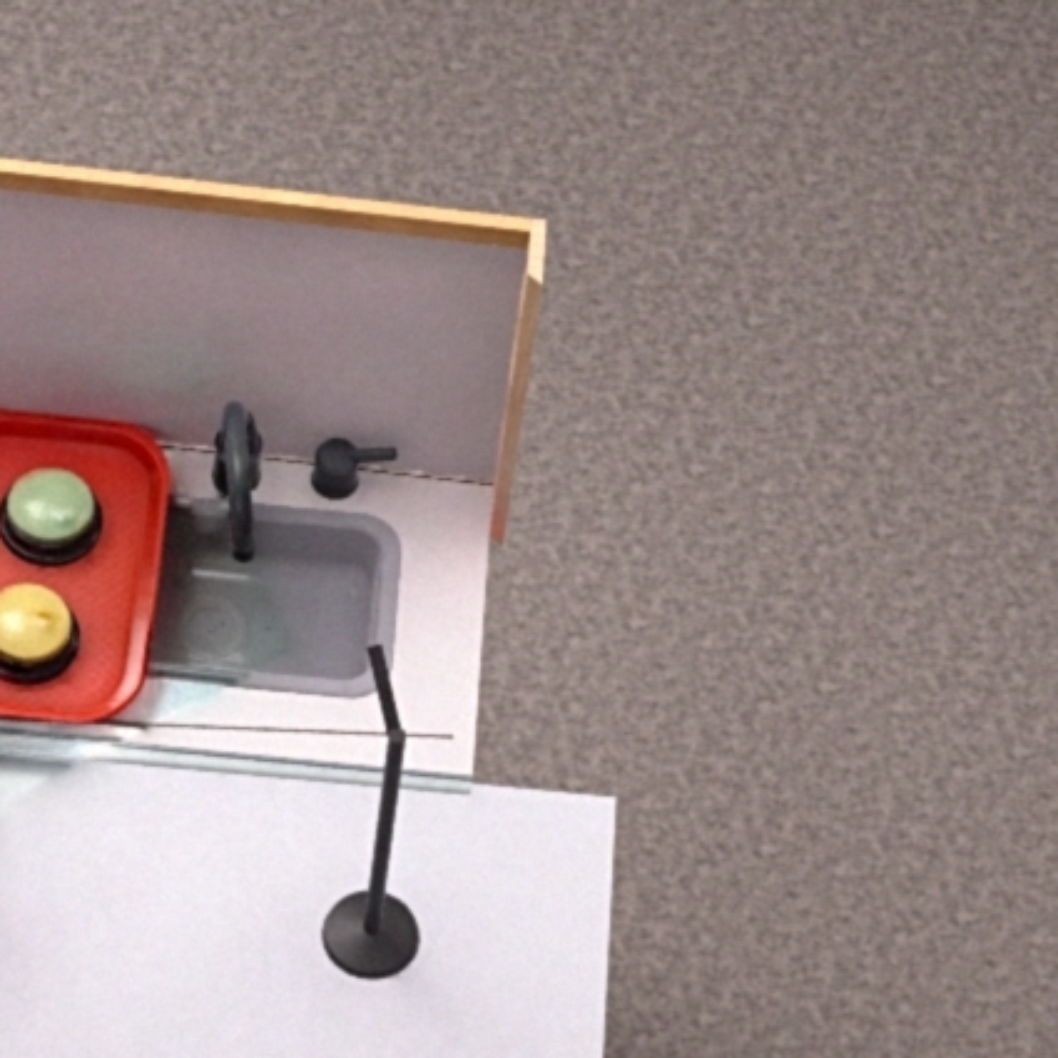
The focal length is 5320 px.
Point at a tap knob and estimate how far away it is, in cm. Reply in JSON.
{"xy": [329, 484], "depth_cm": 452.4}
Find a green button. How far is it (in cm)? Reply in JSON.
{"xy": [56, 516], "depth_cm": 447.2}
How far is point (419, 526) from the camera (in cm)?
452.7
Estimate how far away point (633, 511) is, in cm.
542.3
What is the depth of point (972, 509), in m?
5.434
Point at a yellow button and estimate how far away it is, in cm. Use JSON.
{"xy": [36, 646], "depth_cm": 440.3}
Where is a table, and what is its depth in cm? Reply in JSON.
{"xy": [439, 718], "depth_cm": 442.0}
